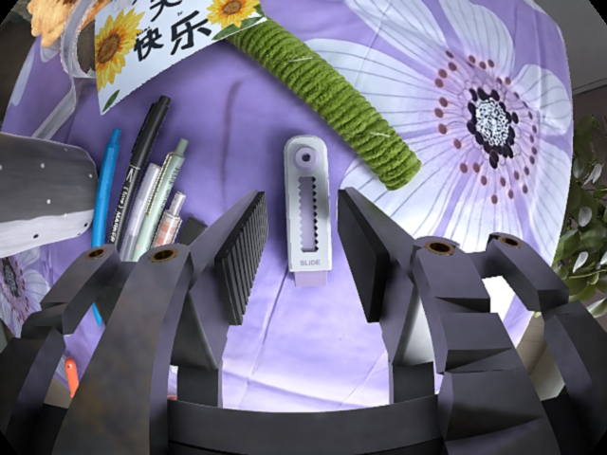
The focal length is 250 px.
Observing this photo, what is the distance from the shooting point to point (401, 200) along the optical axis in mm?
133

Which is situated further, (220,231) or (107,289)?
(220,231)

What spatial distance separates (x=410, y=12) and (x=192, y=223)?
0.201 metres

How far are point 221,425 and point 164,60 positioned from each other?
0.489ft

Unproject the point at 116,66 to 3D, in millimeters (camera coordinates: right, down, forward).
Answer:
(-112, -96, 99)

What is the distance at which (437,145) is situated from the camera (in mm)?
129

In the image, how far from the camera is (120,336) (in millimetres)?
22

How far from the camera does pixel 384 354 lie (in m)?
0.144

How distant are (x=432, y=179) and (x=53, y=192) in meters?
0.217

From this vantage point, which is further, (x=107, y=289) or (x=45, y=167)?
(x=45, y=167)

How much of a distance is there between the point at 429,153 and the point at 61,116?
278 mm

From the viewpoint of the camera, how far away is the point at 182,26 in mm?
93

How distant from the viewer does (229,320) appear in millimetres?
58

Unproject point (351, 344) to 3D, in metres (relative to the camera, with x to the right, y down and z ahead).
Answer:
(0.030, 0.073, 0.143)

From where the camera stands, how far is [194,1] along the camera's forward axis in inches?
3.51

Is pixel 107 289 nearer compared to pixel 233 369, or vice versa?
pixel 107 289

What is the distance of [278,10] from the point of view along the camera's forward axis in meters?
0.120
